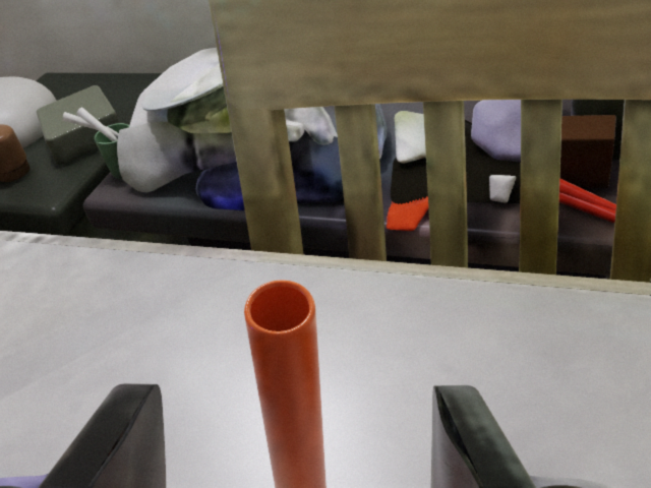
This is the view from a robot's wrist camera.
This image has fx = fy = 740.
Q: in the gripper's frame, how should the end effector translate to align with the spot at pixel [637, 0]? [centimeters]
17.9 centimeters right and 11.9 centimeters up

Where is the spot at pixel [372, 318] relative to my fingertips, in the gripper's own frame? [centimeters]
3.0 centimeters right, 5.3 centimeters down and 27.5 centimeters forward

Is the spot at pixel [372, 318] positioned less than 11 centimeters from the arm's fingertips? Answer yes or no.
no

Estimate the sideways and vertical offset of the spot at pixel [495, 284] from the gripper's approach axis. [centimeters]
9.7 centimeters right and 3.5 centimeters down

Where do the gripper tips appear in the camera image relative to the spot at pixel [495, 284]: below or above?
below

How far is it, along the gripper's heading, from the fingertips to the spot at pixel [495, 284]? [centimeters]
28.2 centimeters

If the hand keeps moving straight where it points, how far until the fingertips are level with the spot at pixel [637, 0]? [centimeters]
31.9 centimeters

